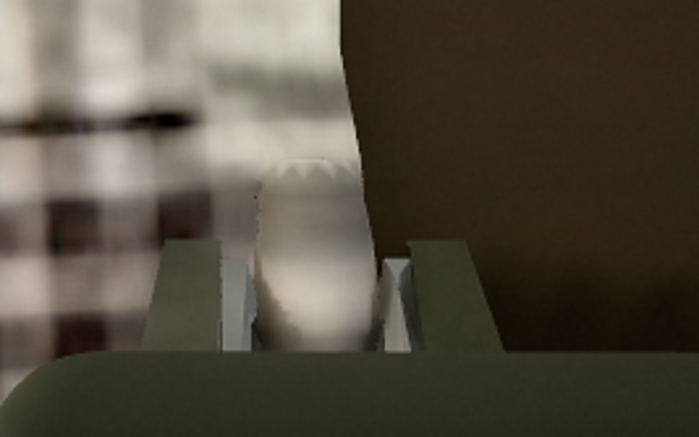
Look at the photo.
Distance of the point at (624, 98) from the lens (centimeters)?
around 16 centimeters

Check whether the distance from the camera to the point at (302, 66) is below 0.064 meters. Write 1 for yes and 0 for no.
0

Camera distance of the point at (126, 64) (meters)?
around 0.12 meters

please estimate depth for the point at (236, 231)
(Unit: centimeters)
around 12 centimeters

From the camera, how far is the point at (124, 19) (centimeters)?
around 12 centimeters

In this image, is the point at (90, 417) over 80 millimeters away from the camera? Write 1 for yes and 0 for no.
0

